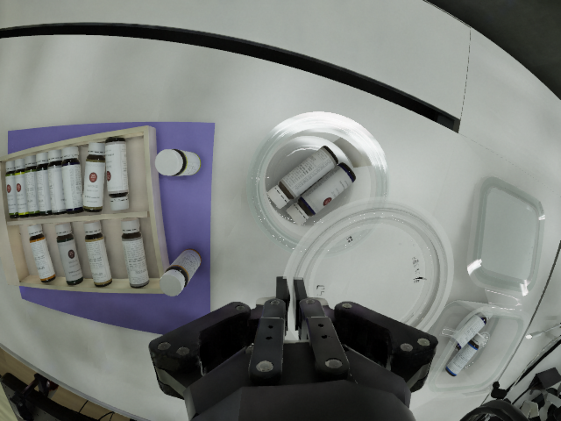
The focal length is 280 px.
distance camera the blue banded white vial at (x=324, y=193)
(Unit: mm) 278 millimetres
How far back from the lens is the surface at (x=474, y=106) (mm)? 297 millimetres
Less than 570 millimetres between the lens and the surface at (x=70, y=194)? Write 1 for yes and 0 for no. 1
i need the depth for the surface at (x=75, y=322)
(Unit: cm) 31.2 centimetres
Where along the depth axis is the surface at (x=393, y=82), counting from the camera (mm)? 288 millimetres
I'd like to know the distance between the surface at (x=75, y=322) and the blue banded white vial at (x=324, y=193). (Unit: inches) 15.3 inches
